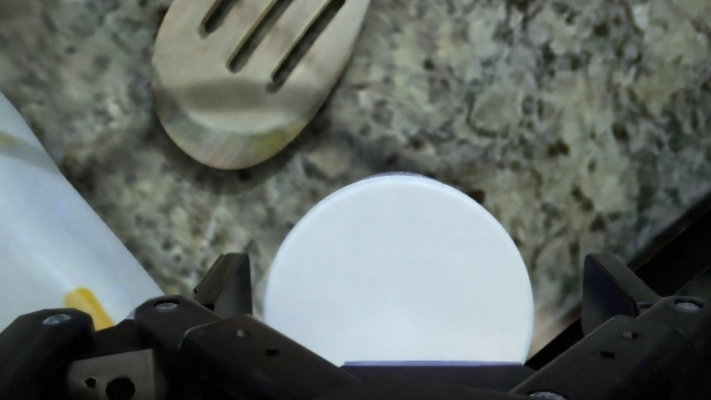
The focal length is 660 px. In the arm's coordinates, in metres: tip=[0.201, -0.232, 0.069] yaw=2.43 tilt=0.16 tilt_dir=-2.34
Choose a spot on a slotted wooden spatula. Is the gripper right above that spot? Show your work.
Slotted wooden spatula: at (188, 70)
Where the gripper would land: (407, 249)
Offset right in the picture ≈ -0.075 m
Offset up in the picture ≈ 0.062 m
Picture right, in the arm's axes = (cos(yaw), sin(yaw)) = (cos(2.43), sin(2.43)) = (-0.757, 0.653)
Picture up, in the arm's axes = (-sin(yaw), cos(yaw)) = (-0.653, -0.757)
Move = offset right * picture right + offset up * picture up = -0.075 * (-0.757, 0.653) + 0.062 * (-0.653, -0.757) = (0.016, -0.096) m
Target = tip + move = (0.201, -0.232) + (0.016, -0.096) = (0.217, -0.328) m
Distance to move = sqrt(0.016^2 + (-0.096)^2) = 0.097 m
Lined up (within 0.02 m)? 0.097 >= 0.02, so no
